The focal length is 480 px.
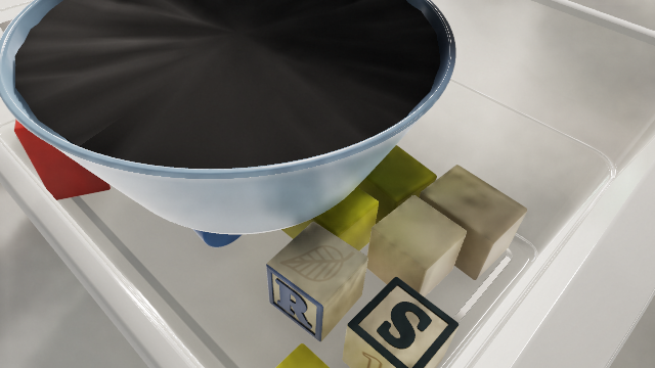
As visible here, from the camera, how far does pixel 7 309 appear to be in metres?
0.21

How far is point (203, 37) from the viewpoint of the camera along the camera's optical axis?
7.68 inches

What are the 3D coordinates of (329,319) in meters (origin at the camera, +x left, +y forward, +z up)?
(-0.001, 0.193, -0.054)

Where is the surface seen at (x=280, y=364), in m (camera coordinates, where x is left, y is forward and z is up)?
(0.016, 0.165, -0.062)

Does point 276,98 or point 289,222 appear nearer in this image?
point 276,98

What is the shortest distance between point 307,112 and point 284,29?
5.7 centimetres

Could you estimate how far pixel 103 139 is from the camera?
0.15 m

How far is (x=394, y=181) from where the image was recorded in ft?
0.75

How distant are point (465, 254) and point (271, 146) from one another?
4.58 inches

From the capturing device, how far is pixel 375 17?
21.4 centimetres

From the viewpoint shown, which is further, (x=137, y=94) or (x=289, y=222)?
(x=289, y=222)

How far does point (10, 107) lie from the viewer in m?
0.15

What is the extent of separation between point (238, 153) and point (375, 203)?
89 mm

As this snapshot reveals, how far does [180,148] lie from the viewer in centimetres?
14.6

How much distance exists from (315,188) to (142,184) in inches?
2.13

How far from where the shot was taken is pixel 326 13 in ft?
0.70

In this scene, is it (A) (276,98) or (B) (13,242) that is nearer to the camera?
(A) (276,98)
